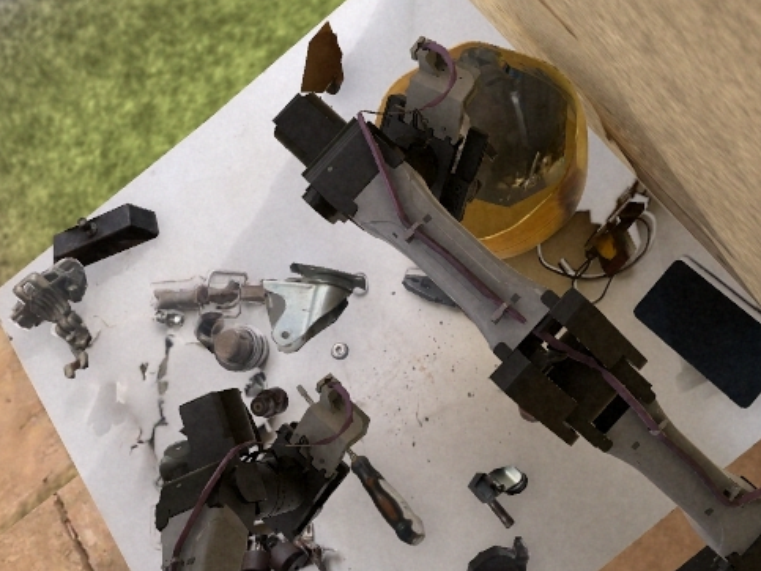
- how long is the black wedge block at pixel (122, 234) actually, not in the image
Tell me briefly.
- around 13.9 cm
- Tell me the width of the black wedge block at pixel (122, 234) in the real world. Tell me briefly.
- Close to 5.3 cm.
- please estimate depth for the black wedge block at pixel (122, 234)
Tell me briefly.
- Approximately 127.4 cm.
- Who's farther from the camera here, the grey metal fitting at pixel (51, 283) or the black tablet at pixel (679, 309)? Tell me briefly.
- the grey metal fitting
